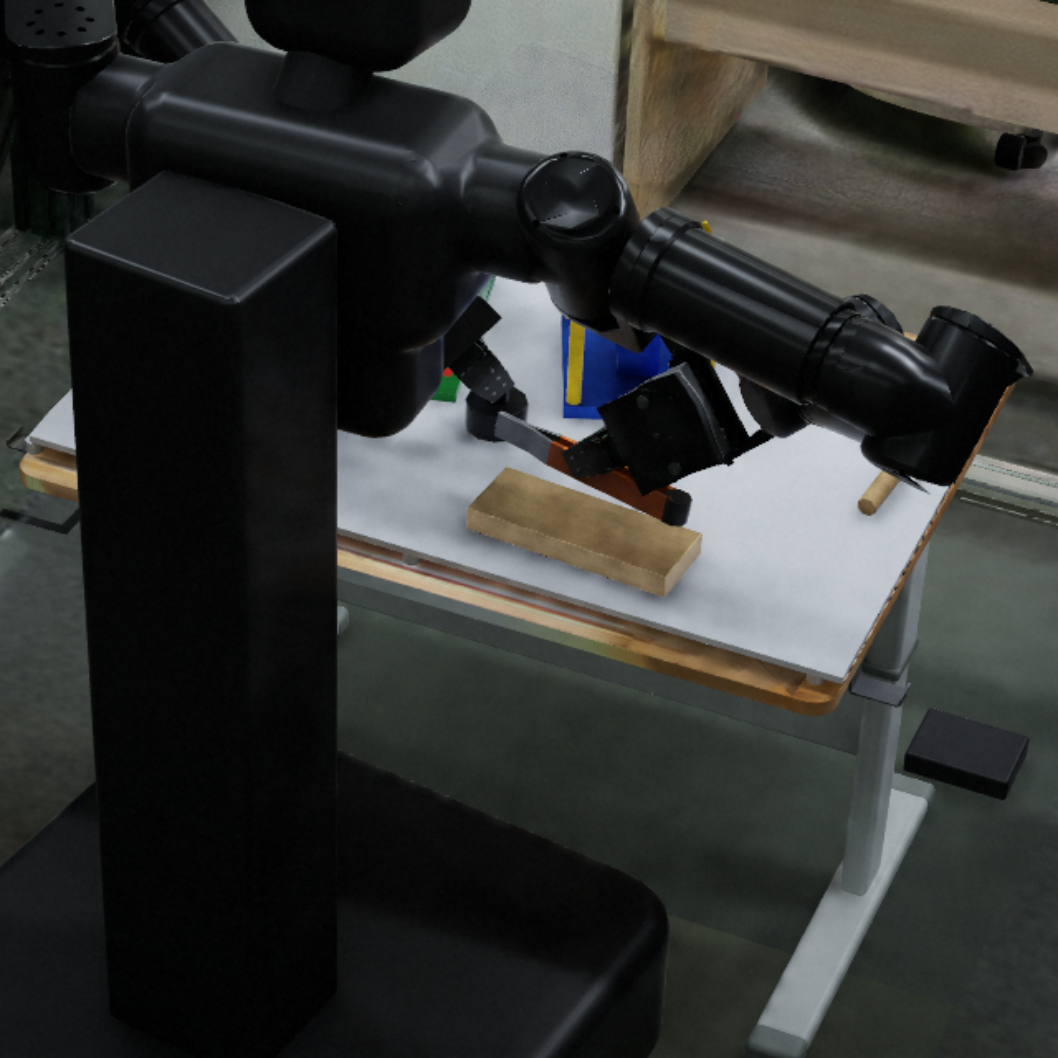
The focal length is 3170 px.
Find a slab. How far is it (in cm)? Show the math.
Location: (518, 501)
Edge pixels: (479, 495), (689, 567)
Size in the image = sqrt((689 - 479)**2 + (567 - 495)**2) = 222 px
Actual size ~ 20.3 cm
Depth = focal length * actual size / size in the image = 3170 * 20.3 / 222 = 289.9 cm
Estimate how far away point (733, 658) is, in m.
2.760
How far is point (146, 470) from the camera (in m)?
2.425
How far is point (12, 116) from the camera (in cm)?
413.7
